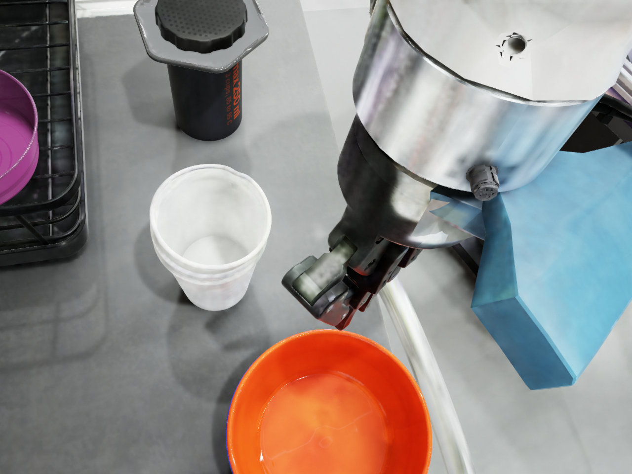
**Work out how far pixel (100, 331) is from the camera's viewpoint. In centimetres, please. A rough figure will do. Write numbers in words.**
Forty-six centimetres

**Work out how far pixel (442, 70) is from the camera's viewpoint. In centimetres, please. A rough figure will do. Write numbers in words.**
Nineteen centimetres

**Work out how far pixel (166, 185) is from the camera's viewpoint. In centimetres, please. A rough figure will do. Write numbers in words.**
Forty centimetres

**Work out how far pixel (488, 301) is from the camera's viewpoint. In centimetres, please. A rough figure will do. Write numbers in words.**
Twenty centimetres

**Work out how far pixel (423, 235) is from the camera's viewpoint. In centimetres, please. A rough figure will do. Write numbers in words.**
Twenty-five centimetres

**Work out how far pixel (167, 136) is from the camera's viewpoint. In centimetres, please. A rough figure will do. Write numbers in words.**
Fifty-five centimetres

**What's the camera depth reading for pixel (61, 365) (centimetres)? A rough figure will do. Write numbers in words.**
Forty-five centimetres

